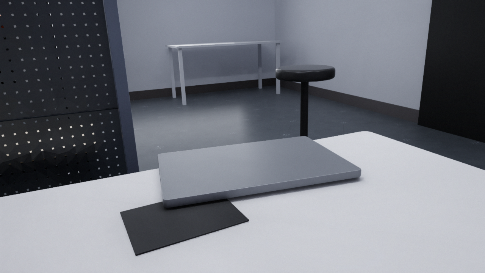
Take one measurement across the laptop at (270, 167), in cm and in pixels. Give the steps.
Real span ≈ 36.7 cm
Edges: (160, 181), (343, 158)
Span in the image = √((343 − 160)² + (181 − 158)²) = 184 px
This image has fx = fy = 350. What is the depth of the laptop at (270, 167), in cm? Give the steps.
Distance = focal length × real span / span in the image = 350 × 36.7 / 184 = 69.8 cm
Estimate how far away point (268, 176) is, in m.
0.638
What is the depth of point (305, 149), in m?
0.777
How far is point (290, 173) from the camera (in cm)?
64.7
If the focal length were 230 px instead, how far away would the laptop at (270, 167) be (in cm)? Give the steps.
Distance = focal length × real span / span in the image = 230 × 36.7 / 184 = 45.9 cm
